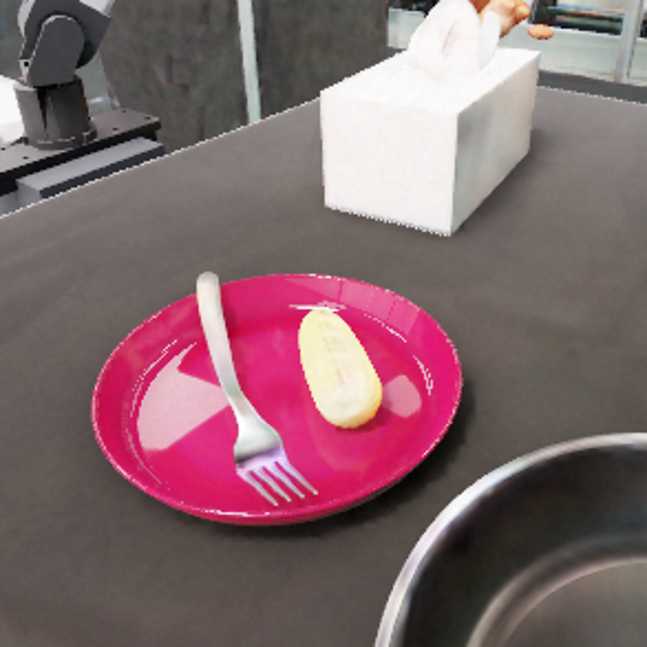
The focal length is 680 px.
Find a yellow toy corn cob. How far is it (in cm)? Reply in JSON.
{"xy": [347, 363], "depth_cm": 33.3}
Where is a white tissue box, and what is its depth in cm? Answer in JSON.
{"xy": [425, 164], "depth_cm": 50.4}
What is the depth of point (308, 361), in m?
0.35
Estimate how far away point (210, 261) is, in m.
0.49
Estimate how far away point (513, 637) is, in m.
0.25
